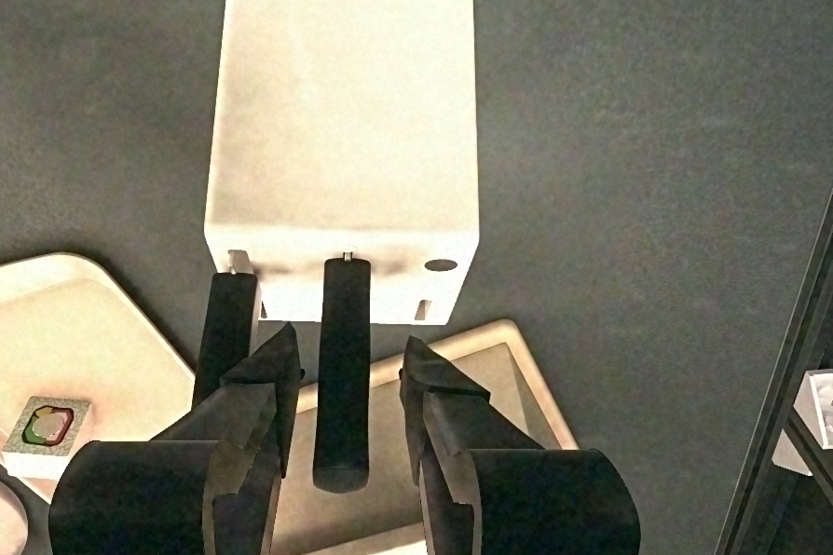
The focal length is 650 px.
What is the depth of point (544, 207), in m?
0.306
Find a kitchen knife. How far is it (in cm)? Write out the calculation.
Position in the image: (349, 310)
Edge pixels: (340, 494), (342, 257)
Span in the image = sqrt((342 - 340)**2 + (494 - 257)**2) = 237 px
Actual span ~ 5.4 cm
Distance = focal length * actual span / span in the image = 650 * 5.4 / 237 = 14.8 cm
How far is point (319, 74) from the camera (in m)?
0.169
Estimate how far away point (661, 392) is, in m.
0.376
